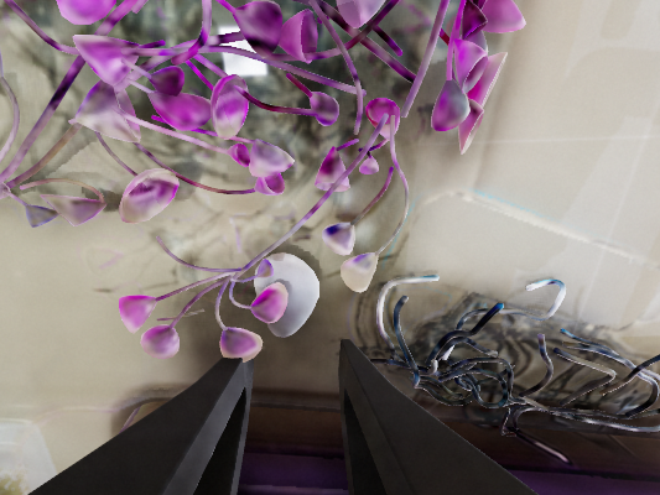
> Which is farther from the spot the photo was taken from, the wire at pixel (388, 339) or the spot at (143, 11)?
wire at pixel (388, 339)
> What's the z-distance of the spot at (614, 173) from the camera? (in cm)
10.7
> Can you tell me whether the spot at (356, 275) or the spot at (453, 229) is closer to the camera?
spot at (356, 275)
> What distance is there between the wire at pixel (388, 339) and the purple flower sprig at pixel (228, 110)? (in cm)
8.8
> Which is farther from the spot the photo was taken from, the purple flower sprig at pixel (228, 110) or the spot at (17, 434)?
spot at (17, 434)
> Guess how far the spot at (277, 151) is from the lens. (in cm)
7.8
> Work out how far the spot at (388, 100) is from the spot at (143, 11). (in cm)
6.0
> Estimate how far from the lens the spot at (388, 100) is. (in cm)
8.0
